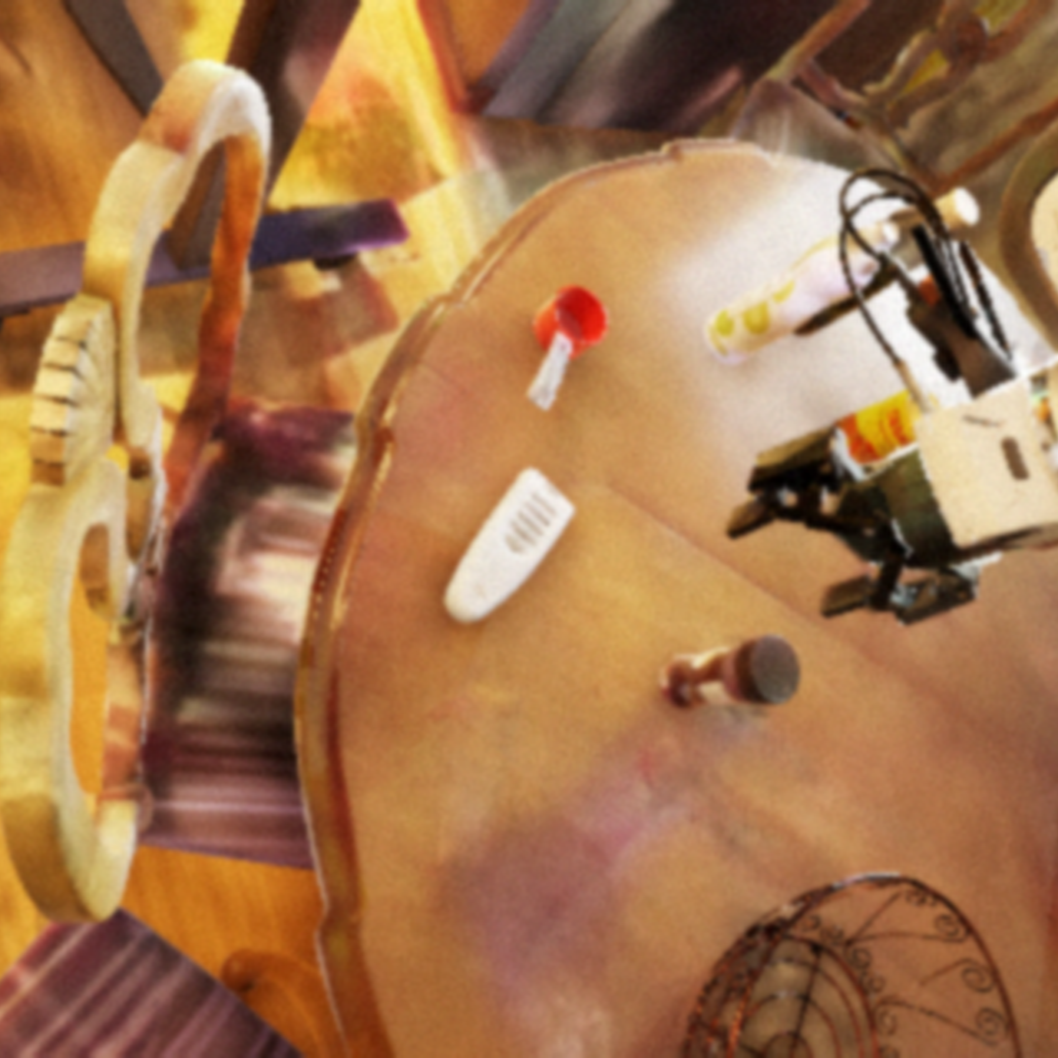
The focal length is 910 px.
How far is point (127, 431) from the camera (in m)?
0.480
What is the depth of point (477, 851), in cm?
62.0
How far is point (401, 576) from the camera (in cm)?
63.5
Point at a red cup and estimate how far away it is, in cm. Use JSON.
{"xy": [583, 328], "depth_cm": 77.1}
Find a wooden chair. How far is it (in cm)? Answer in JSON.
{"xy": [229, 583], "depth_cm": 84.4}
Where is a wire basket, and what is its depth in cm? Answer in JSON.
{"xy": [891, 877], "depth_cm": 67.2}
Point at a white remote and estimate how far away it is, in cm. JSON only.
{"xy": [490, 570], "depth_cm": 64.6}
